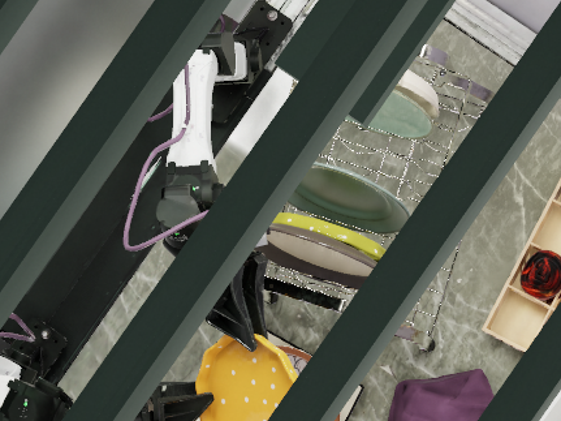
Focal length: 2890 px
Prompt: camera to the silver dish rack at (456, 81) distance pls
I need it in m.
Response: approximately 4.28 metres

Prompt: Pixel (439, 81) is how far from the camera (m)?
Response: approximately 4.53 metres

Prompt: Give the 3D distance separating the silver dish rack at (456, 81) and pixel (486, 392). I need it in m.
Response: approximately 0.50 metres

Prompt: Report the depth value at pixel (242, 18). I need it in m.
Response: approximately 4.59 metres

